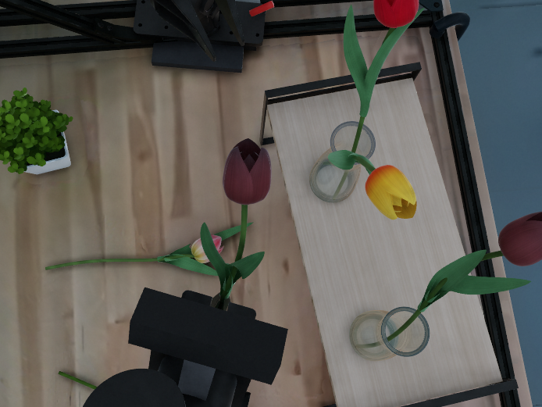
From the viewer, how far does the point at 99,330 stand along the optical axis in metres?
0.844

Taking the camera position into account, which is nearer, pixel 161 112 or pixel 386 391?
pixel 386 391

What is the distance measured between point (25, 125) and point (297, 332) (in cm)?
45.5

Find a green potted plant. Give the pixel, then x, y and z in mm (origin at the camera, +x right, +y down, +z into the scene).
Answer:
(13, 130), at (-323, -92, 756)

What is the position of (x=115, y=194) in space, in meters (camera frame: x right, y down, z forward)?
(-0.230, -0.013, 0.892)

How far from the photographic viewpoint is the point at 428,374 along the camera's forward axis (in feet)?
2.327

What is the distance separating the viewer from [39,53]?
93.2 centimetres

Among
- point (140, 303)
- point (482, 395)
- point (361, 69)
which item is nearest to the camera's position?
point (140, 303)

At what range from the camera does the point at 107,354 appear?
2.744ft

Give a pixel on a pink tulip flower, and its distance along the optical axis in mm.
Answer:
(197, 265), 865 mm

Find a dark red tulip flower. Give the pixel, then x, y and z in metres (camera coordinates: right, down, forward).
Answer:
(237, 181), at (-0.023, -0.015, 0.425)

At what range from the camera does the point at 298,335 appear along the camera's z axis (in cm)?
85.7

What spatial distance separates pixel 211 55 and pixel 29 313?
483 millimetres

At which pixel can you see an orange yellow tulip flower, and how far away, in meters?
(383, 179), 0.463 meters

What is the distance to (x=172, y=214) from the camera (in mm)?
890

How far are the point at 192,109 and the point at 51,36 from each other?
25.5cm

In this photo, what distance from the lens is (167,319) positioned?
351mm

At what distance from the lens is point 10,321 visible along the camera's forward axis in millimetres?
840

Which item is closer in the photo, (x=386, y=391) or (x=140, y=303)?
(x=140, y=303)

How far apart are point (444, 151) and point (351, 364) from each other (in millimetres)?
394

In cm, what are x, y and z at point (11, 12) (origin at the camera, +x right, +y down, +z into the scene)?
(-40.3, -29.7, 93.4)
